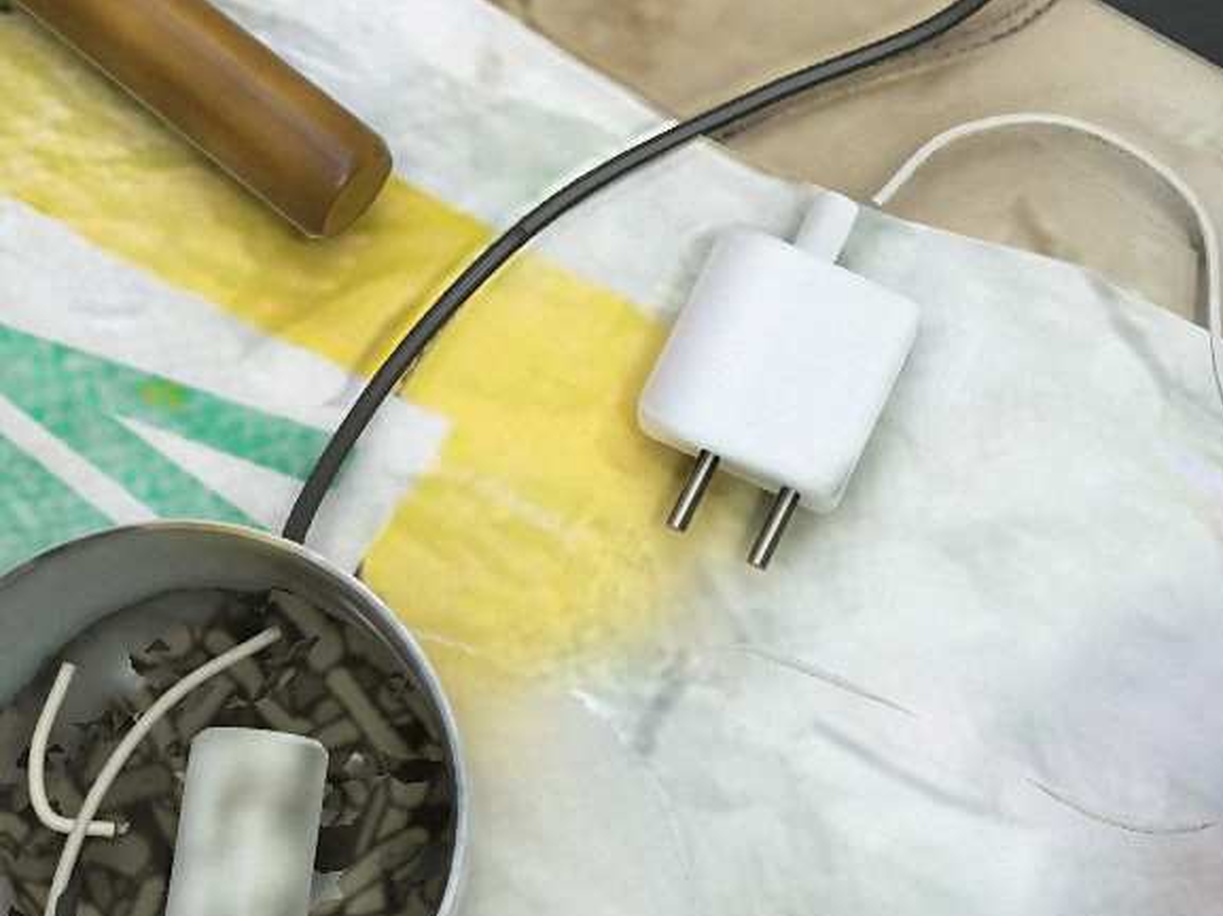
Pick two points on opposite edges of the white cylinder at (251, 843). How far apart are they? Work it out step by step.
Physical span ≈ 2.7 cm
Opposite edges: (178, 833), (315, 852)
Span in pixels = √((315 − 178)² + (852 − 833)²) = 138 px
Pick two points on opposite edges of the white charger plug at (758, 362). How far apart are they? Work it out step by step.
Physical span ≈ 4.7 cm
Opposite edges: (676, 322), (875, 420)
Span in pixels = √((875 − 676)² + (420 − 322)²) = 222 px
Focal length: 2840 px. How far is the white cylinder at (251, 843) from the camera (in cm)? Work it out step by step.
Distance = focal length × physical span / span in pixels = 2840 × 2.7 / 138 = 55.6 cm
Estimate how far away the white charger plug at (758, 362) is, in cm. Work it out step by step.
Distance = focal length × physical span / span in pixels = 2840 × 4.7 / 222 = 60.1 cm
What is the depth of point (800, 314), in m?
0.611
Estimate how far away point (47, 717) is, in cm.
55.4
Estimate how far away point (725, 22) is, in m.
0.662
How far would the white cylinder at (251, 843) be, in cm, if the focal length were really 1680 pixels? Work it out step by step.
Distance = focal length × physical span / span in pixels = 1680 × 2.7 / 138 = 32.9 cm
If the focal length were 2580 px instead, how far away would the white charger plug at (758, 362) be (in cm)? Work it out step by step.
Distance = focal length × physical span / span in pixels = 2580 × 4.7 / 222 = 54.6 cm
